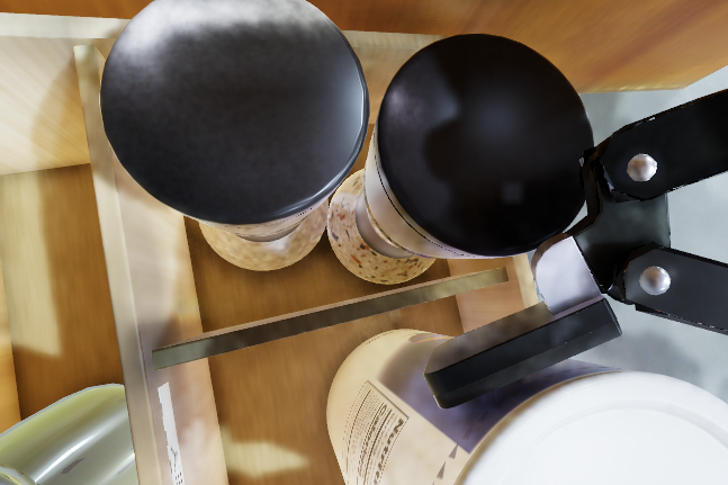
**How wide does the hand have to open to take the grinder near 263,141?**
2.3 inches

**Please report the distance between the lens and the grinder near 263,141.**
4.5 inches

